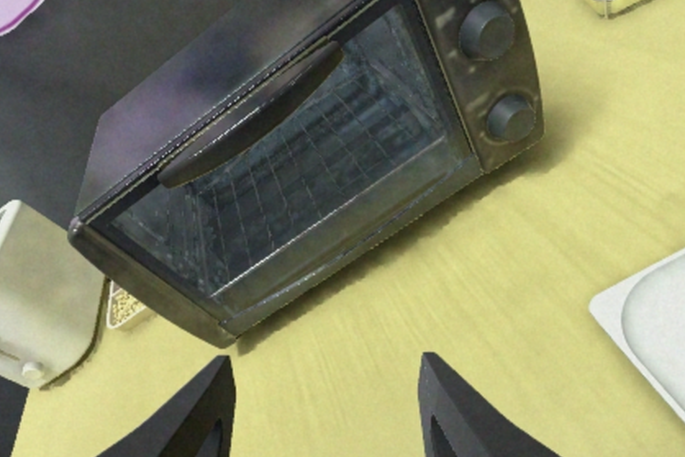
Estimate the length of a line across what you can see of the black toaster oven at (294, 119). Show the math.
Real span ≈ 26.9 cm
Edges: (224, 13), (377, 243)
Apparent span = √((377 - 224)² + (243 - 13)²) = 276 px
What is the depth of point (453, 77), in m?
0.33
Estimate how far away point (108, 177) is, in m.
0.35
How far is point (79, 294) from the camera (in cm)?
65.1
